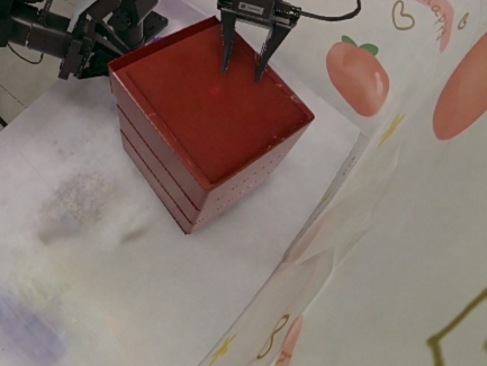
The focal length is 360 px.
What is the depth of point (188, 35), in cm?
51.6
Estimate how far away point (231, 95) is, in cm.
44.4
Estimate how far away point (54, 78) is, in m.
1.57
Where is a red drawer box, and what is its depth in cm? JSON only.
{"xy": [215, 154], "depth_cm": 40.1}
